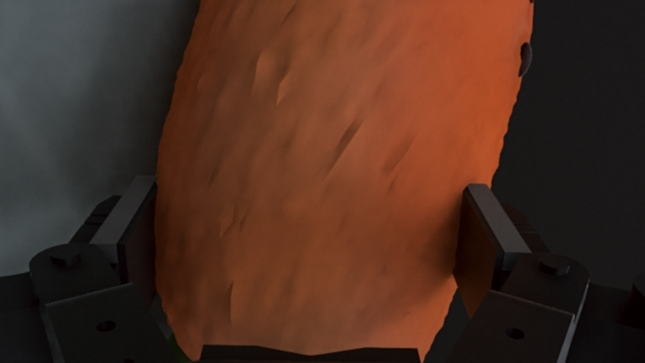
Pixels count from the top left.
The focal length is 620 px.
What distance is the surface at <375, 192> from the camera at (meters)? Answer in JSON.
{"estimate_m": 0.122}
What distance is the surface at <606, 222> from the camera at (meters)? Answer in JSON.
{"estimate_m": 0.844}
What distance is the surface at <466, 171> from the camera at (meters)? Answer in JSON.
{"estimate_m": 0.144}
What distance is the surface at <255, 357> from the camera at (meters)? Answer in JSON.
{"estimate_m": 0.087}
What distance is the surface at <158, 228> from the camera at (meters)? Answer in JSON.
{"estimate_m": 0.136}
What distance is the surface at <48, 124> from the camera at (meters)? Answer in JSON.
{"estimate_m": 0.138}
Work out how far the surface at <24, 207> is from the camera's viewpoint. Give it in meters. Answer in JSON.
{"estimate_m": 0.137}
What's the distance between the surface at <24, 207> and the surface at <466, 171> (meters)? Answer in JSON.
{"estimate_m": 0.100}
